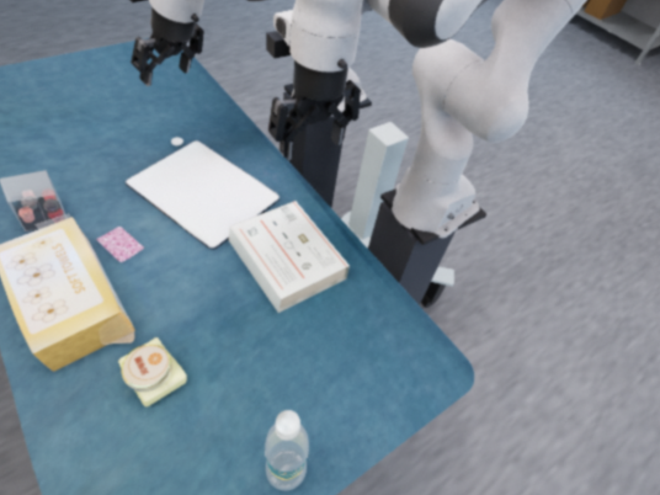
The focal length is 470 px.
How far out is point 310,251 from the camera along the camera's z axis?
96.1 centimetres

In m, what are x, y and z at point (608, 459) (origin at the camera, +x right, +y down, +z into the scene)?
(0.927, 0.706, 1.525)

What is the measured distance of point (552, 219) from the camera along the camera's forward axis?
223.0 cm

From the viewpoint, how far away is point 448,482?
1.427m

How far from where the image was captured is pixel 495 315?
183.9cm

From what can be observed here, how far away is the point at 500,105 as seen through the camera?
781 millimetres

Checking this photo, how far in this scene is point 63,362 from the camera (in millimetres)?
789

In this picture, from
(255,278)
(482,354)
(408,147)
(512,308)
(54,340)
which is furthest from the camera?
(408,147)

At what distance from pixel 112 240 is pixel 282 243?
13.82 inches

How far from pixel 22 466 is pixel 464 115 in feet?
4.884

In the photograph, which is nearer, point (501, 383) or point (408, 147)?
point (501, 383)

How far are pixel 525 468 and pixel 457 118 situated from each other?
119.8 centimetres

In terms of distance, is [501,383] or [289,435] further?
[501,383]

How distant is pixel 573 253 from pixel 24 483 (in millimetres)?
2208

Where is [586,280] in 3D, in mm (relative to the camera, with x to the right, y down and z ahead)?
(1121, 143, 2012)

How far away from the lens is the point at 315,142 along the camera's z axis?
1402mm

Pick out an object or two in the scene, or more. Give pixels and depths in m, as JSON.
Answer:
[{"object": "orange tissue pack", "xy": [58, 266], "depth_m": 0.835}, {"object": "pink rectangle", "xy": [120, 249], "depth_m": 0.960}, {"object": "yellow sponge", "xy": [175, 379], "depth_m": 0.781}, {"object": "white board", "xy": [191, 179], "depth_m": 1.105}, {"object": "clear plastic box", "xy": [33, 195], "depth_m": 0.912}, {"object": "clear water bottle", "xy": [282, 453], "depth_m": 0.601}]

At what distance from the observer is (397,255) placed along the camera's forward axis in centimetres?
115.8
